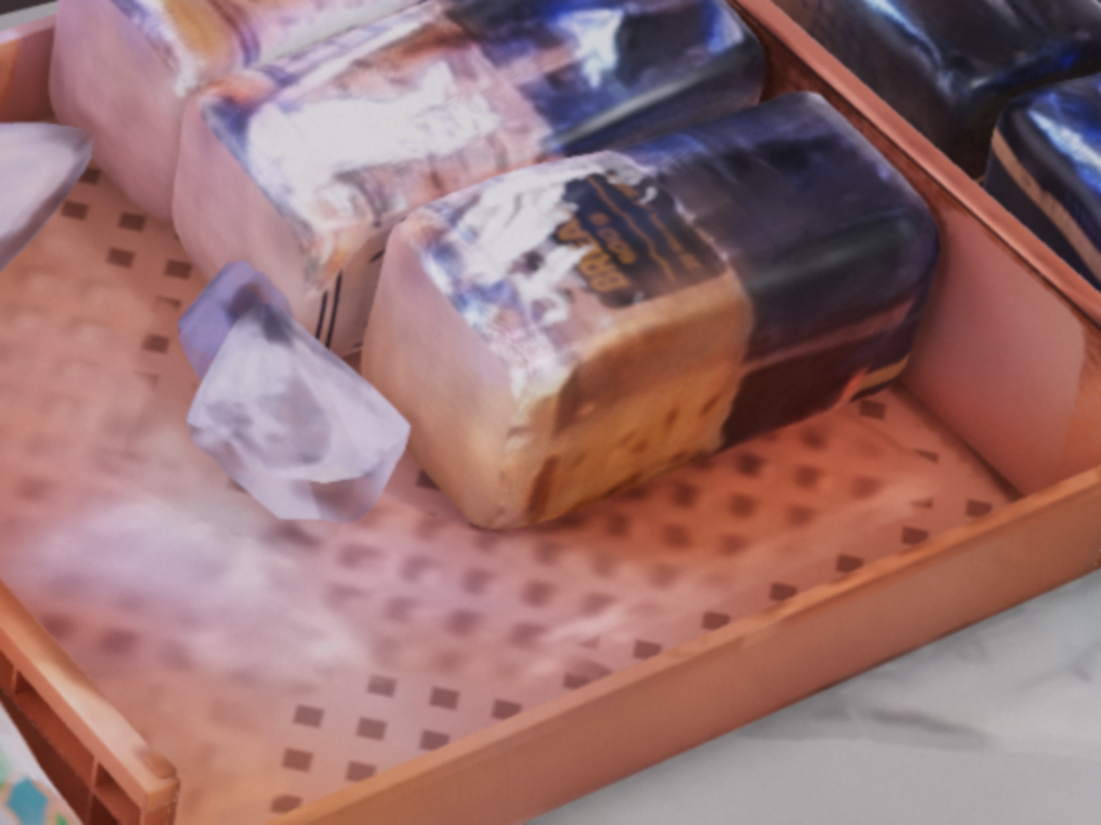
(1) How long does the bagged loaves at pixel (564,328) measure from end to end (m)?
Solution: Roughly 0.34 m
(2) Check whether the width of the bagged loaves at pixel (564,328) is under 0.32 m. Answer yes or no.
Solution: Yes
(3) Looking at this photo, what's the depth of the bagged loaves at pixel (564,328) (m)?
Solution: Roughly 2.40 m
